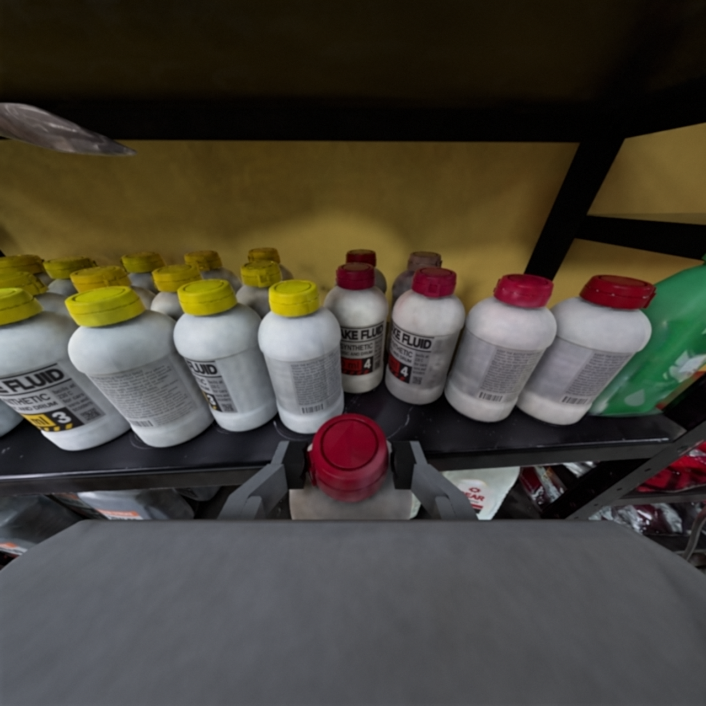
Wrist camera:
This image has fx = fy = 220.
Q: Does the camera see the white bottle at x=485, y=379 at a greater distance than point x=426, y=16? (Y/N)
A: Y
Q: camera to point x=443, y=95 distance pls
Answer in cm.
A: 24.8cm
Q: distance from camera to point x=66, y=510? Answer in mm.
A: 371mm
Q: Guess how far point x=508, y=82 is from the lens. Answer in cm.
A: 22.0cm
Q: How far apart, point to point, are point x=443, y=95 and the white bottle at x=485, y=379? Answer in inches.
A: 12.4in
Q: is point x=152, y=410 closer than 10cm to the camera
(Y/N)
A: N
